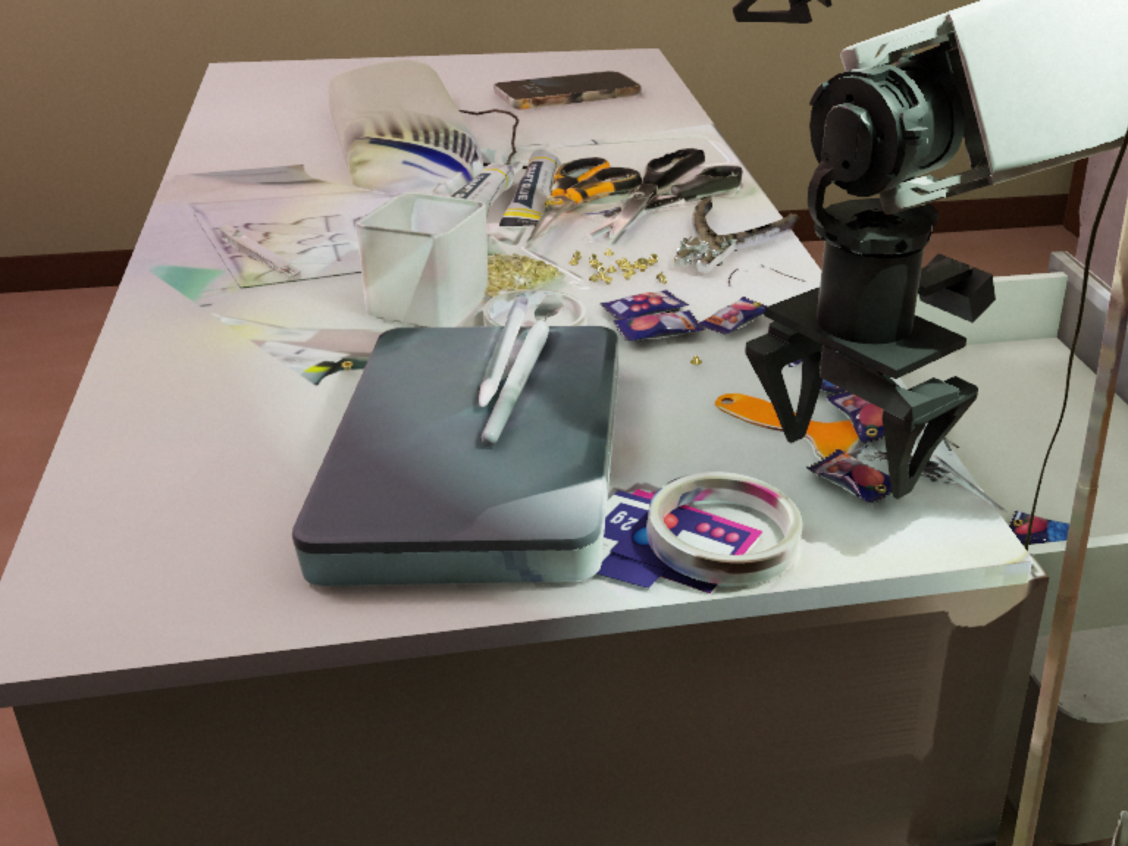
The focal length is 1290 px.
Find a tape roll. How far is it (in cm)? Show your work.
Location: (790, 520)
Opposite edges: (647, 518), (800, 537)
Span in pixels = √((800 - 647)² + (537 - 518)²) = 154 px
Real span ≈ 9.0 cm
Distance = focal length × real span / span in pixels = 1290 × 9.0 / 154 = 75.4 cm
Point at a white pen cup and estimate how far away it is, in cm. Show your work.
Location: (409, 237)
Opposite edges: (359, 259), (487, 259)
Span in pixels = 487 - 359 = 128 px
Real span ≈ 10.3 cm
Distance = focal length × real span / span in pixels = 1290 × 10.3 / 128 = 103.8 cm
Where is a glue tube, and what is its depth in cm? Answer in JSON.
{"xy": [535, 191], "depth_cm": 123.2}
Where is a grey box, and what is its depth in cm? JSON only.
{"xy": [469, 572], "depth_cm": 72.9}
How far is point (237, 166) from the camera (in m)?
1.330
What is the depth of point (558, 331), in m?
0.938
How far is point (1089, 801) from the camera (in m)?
1.424
